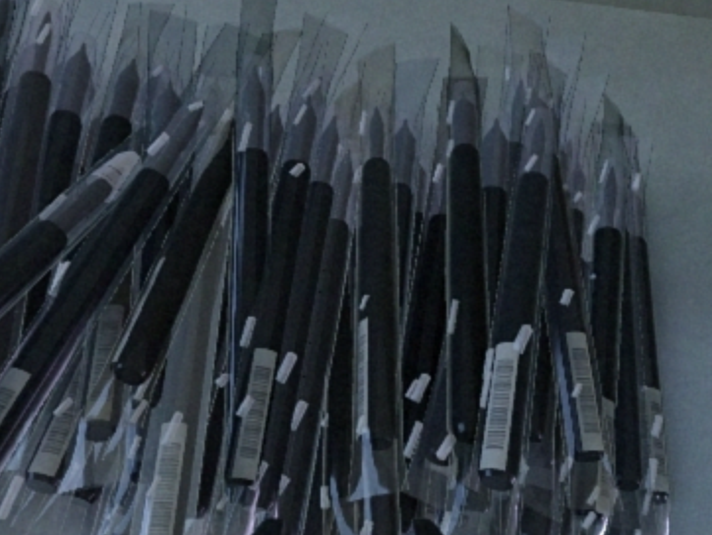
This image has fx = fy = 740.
Q1. Find the distance between point column 673, row 374 and the camera. I need it in m. Round it. Tell me briefly.
A1. Close to 0.23 m.

Q2. I'd like the distance from the camera to point column 421, row 10. I need it in m. Round it. Tell me briefly.
A2. Roughly 0.32 m.

Q3. I'd like the distance from the camera to point column 644, row 14. I need it in m. Round it. Tell me briefly.
A3. Maybe 0.35 m.

Q4. Give the depth of point column 655, row 67 relative to the camera. I need it in m. Round it. Answer in a sentence.
A4. Its depth is about 0.33 m.

Q5. Point column 368, row 2 is how far from the camera in m? Round it. Tell me briefly.
A5. 0.31 m.

